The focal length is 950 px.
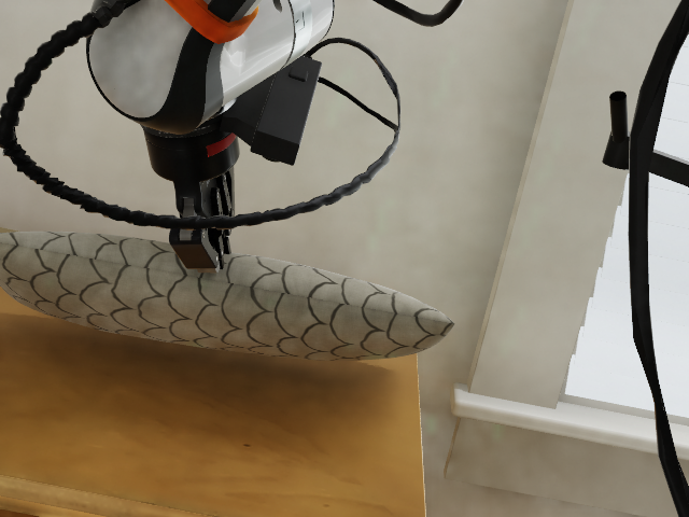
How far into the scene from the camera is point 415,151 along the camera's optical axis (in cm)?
119.8

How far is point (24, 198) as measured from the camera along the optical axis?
124.4 centimetres

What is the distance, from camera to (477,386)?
1.27 meters

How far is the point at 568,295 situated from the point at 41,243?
680 mm

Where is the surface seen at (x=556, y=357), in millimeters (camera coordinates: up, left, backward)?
(-130, -279, -1255)

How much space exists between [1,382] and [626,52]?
0.77 meters

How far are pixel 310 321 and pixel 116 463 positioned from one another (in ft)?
0.66

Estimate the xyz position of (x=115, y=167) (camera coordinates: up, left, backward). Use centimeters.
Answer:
(11.7, 29.4, -122.3)

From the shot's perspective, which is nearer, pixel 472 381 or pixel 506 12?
pixel 506 12

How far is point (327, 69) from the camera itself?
3.831ft

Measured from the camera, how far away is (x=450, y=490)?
136.9cm

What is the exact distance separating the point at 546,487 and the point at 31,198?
0.80 metres

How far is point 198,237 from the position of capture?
0.76m

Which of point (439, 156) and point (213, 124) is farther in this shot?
point (439, 156)

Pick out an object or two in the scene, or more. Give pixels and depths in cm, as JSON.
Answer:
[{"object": "patterned pillow", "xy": [334, 331], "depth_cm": 84.4}]

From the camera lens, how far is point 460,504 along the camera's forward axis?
4.516ft

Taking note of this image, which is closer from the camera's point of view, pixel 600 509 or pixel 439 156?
pixel 439 156

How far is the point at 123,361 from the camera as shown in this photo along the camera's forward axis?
0.94 m
